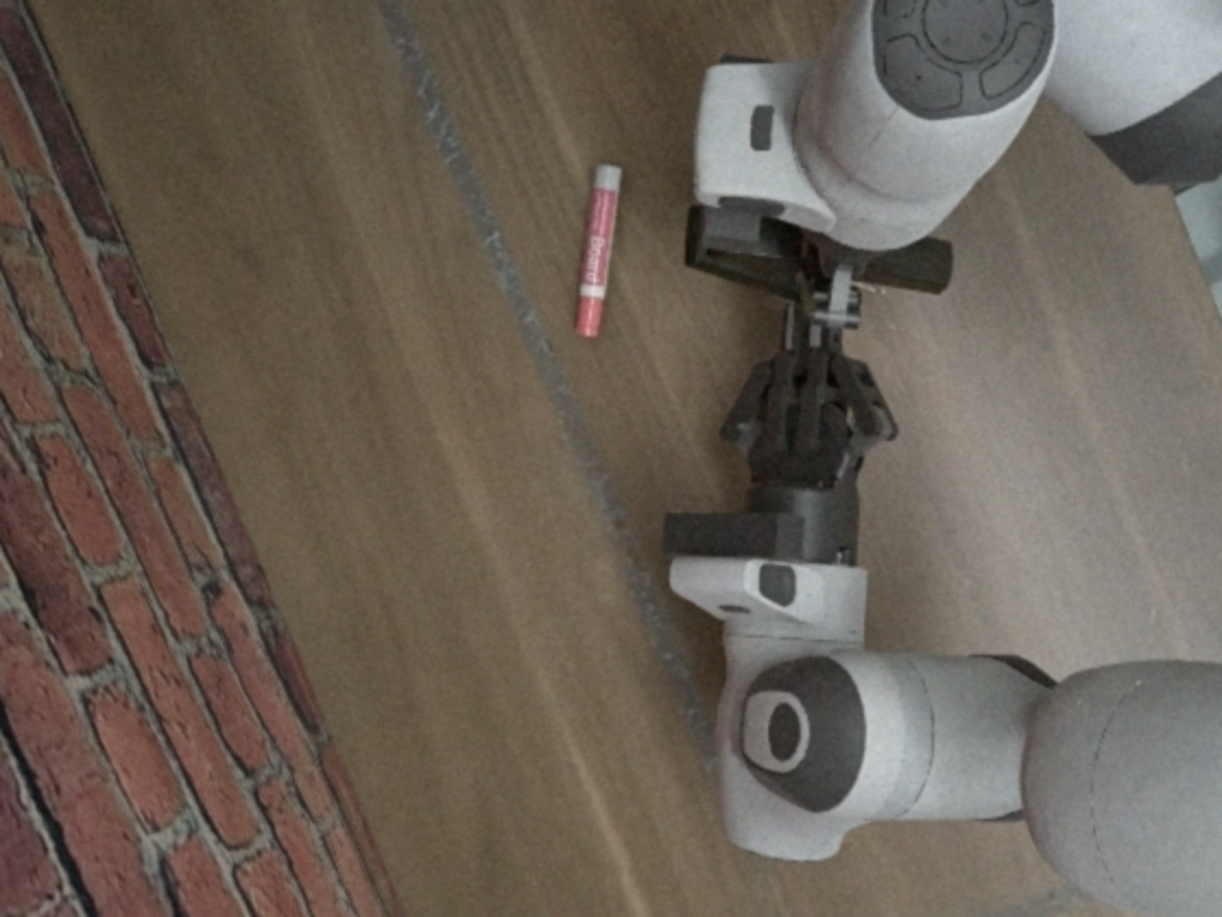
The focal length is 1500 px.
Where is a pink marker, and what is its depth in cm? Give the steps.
Position in the image: (603, 186)
Edge pixels: (591, 296), (609, 166)
Size in pixels = sqrt((609 - 591)^2 + (296 - 166)^2) = 131 px
Physical size ≈ 9.4 cm
Distance from the camera = focal length * physical size / size in pixels = 1500 * 9.4 / 131 = 107.6 cm
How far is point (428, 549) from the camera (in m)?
1.12
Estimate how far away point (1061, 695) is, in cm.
65.4
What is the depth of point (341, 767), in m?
1.15
